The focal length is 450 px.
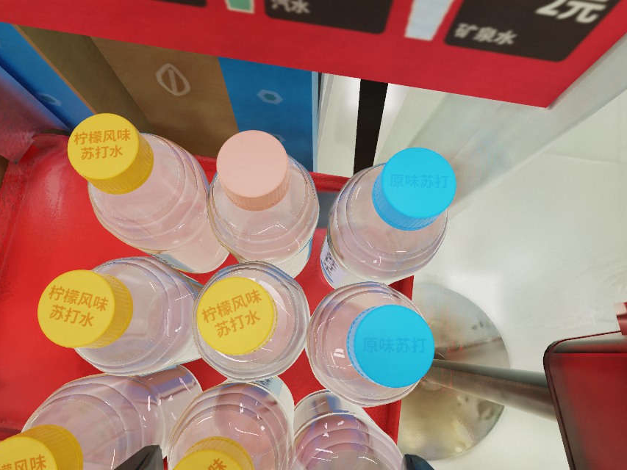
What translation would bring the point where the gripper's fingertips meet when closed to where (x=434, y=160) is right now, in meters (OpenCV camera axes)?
(0.056, -0.080, 0.090)

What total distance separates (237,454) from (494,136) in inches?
7.85

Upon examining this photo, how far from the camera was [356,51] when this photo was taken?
172mm

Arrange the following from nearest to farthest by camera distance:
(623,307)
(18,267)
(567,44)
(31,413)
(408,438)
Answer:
(567,44), (623,307), (31,413), (18,267), (408,438)

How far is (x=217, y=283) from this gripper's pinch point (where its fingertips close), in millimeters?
93

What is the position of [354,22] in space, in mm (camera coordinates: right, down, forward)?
(14, -74, 158)

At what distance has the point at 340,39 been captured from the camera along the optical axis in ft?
0.55

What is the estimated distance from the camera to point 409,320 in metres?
0.17

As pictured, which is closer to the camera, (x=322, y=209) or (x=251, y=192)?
(x=251, y=192)

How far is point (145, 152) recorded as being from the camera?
0.19 metres

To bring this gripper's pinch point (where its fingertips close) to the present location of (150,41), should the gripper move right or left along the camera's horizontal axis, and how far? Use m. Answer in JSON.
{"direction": "left", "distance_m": 0.060}

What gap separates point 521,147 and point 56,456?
0.767 ft

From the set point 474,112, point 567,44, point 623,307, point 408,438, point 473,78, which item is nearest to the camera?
point 567,44

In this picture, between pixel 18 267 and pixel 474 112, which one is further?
pixel 18 267

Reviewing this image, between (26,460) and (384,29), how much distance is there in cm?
19.9

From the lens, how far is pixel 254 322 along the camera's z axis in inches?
6.76

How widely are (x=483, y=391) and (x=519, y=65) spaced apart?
1.793 ft

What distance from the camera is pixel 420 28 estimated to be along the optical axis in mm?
156

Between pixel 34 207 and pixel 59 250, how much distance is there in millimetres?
45

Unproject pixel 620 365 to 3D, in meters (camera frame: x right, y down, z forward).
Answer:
(0.178, 0.076, 0.268)

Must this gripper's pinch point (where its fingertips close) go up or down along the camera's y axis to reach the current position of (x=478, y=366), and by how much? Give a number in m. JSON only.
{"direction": "down", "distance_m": 0.143}

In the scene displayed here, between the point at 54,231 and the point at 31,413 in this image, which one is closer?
the point at 31,413

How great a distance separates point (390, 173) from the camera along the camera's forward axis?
0.591ft

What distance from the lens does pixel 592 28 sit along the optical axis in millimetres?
145

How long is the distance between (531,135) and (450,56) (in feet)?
0.22

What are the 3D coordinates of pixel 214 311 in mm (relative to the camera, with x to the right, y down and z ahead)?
(-38, 29, 172)

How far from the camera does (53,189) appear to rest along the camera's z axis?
1.257 feet
